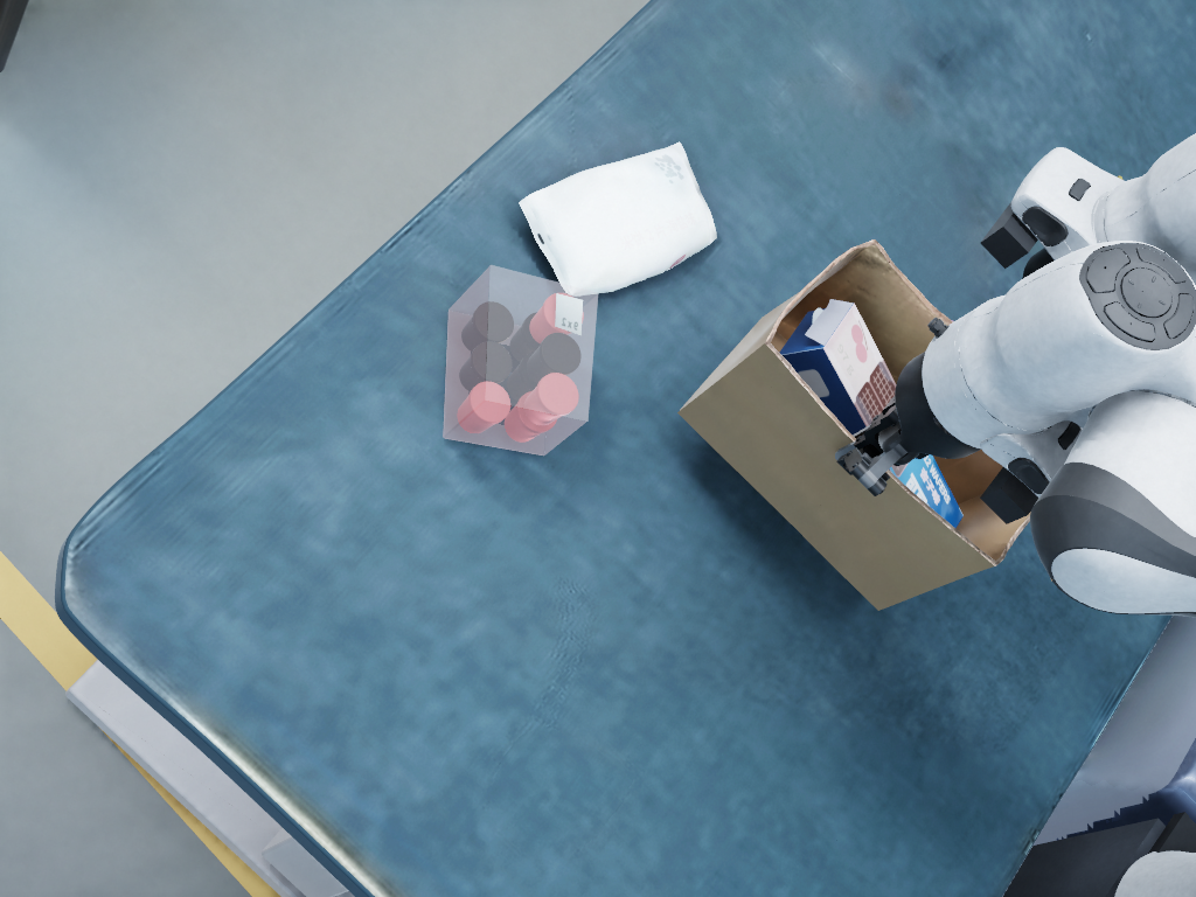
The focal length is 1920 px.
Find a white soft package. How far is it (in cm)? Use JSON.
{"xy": [606, 238], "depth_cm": 153.6}
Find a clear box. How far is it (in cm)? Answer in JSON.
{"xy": [556, 322], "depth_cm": 144.1}
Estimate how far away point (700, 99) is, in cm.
166.9
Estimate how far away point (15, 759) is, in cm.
197.7
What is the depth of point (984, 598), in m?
1.631
